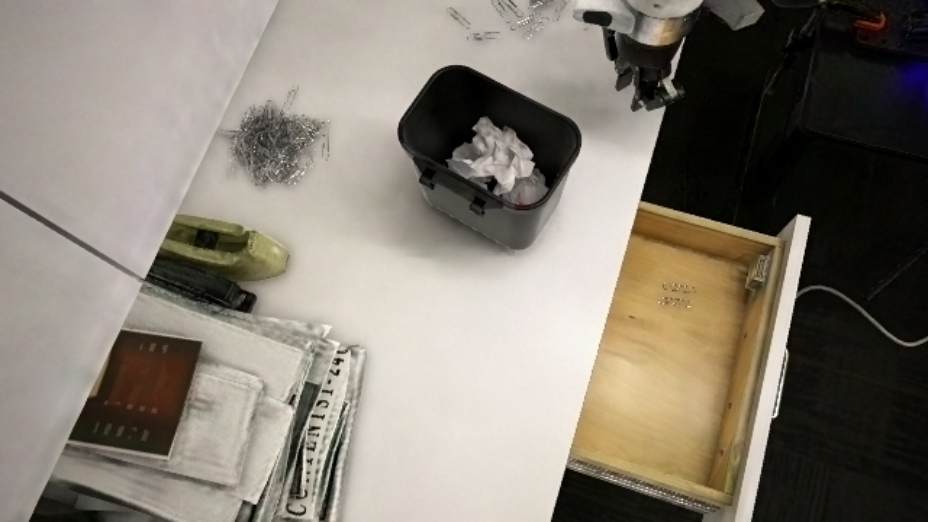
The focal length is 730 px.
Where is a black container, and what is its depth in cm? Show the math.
Position in the image: (470, 90)
Opposite edges: (404, 114), (561, 194)
Size in the image = √((561 − 404)² + (194 − 114)²) = 176 px
True size ≈ 19.8 cm
Depth = focal length × true size ÷ size in the image = 730 × 19.8 ÷ 176 = 82.1 cm
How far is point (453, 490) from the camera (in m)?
0.840
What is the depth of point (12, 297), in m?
0.352
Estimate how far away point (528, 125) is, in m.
0.853
